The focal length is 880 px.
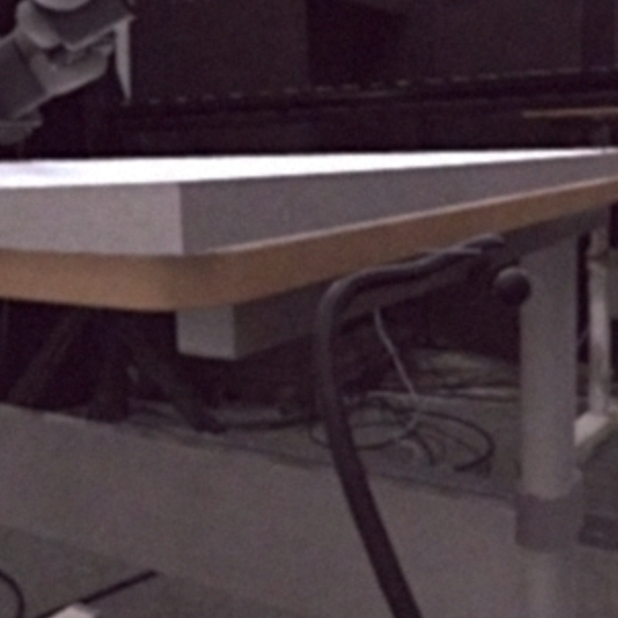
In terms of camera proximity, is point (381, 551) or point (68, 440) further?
point (68, 440)

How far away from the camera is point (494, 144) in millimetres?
2341

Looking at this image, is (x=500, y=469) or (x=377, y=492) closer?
(x=377, y=492)

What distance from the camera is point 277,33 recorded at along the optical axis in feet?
6.495

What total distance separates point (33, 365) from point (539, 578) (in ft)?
4.739

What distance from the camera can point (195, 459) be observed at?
0.837m

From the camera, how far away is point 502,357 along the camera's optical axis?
2405 mm

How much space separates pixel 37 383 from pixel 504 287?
166.6 centimetres

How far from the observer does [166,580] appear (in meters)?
1.408

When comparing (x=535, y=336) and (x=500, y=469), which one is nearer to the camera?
(x=535, y=336)

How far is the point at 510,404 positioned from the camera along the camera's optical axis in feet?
7.129

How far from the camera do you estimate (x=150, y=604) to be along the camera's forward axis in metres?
1.337

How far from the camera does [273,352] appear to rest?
214.0 centimetres

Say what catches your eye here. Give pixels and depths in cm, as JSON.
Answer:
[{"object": "desk cable", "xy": [352, 490], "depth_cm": 23.4}]

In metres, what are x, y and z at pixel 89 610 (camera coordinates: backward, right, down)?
(-1.254, -0.300, 0.411)

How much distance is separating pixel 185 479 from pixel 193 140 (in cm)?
142.8

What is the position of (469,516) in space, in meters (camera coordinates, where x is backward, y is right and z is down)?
(-0.688, 0.124, 0.159)

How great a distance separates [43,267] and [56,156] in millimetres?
1931
